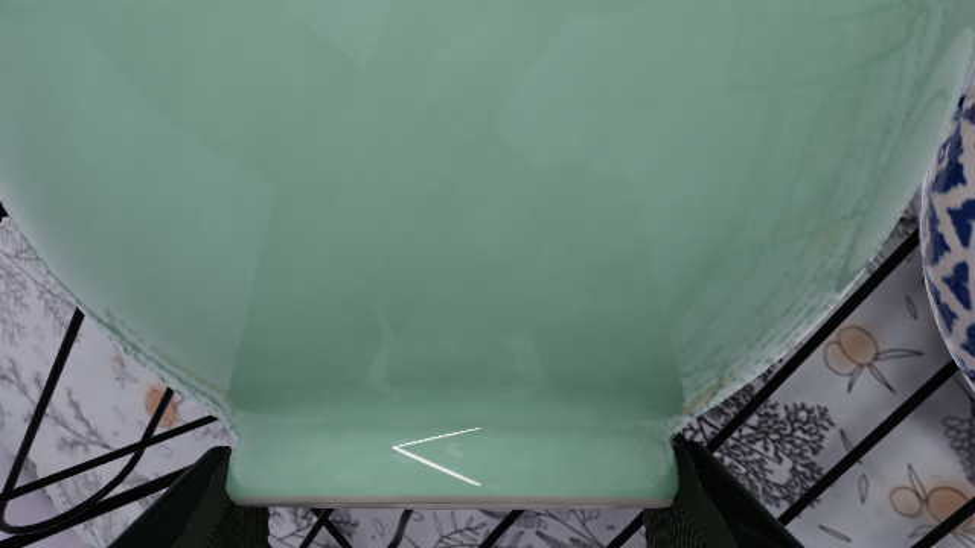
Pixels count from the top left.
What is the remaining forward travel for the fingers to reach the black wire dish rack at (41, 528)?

Looking down the gripper's axis, the fingertips are behind the black wire dish rack at (41, 528) by 181 mm.

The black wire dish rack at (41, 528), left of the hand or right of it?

With the gripper as reference, the black wire dish rack at (41, 528) sits to the left.

